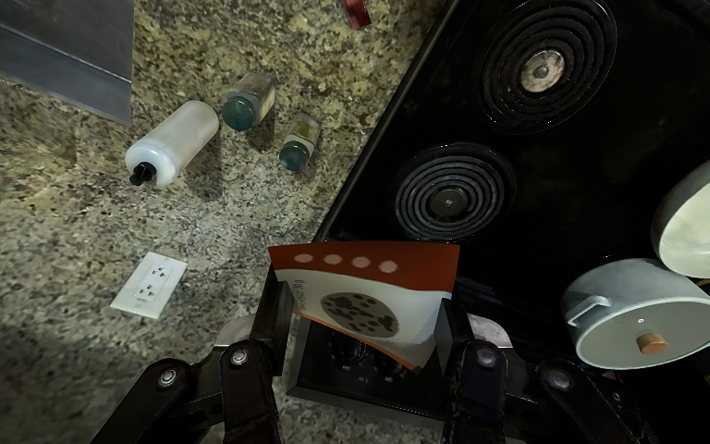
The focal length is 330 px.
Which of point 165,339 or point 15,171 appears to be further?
point 15,171

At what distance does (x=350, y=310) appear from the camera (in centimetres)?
13.5

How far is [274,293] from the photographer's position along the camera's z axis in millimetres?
117

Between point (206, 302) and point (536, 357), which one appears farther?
point (536, 357)

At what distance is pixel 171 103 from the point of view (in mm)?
560

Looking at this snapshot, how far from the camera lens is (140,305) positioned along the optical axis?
0.52 m

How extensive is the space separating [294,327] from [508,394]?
564mm

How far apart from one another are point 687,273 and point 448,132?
0.53m

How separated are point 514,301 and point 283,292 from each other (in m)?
0.77

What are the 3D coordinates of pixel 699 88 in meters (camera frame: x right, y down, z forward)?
(0.476, -0.185, 0.455)

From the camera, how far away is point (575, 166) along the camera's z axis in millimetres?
540

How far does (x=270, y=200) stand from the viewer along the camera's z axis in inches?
26.99

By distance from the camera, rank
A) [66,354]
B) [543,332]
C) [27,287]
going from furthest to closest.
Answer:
1. [543,332]
2. [27,287]
3. [66,354]

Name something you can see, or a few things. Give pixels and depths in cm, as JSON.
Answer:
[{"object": "jar", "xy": [255, 96], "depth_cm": 45.6}, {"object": "soap dispenser", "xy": [157, 170], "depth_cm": 43.1}, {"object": "pot lid", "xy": [653, 326], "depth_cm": 60.4}]

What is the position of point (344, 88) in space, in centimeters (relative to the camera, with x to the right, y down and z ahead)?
(-1.7, -21.6, 53.3)

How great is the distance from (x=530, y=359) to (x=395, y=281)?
2.254 feet

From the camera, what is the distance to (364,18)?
463mm

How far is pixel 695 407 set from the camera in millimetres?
738
